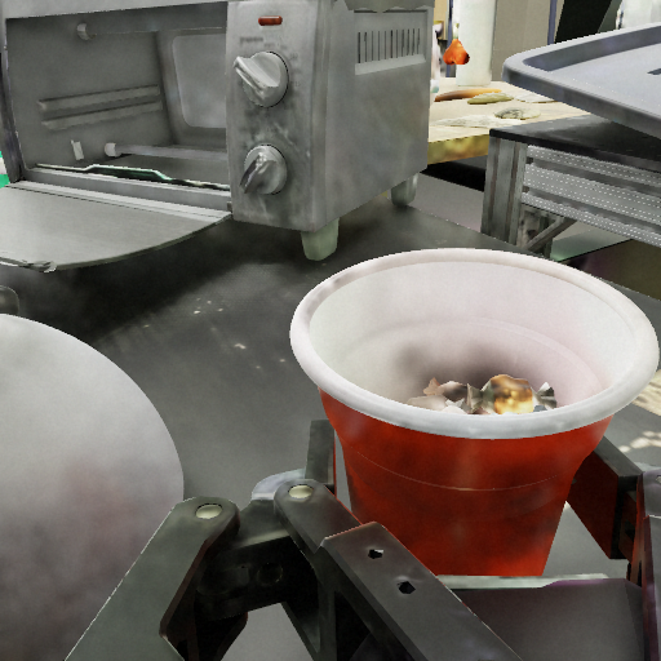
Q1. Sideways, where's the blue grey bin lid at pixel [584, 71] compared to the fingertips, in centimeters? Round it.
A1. Estimate: 17 cm right.

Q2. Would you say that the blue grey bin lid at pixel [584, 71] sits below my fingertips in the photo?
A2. No.

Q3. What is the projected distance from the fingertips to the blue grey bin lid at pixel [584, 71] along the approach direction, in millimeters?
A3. About 340 mm along the axis.

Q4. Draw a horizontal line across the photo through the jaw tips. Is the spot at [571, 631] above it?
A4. No.

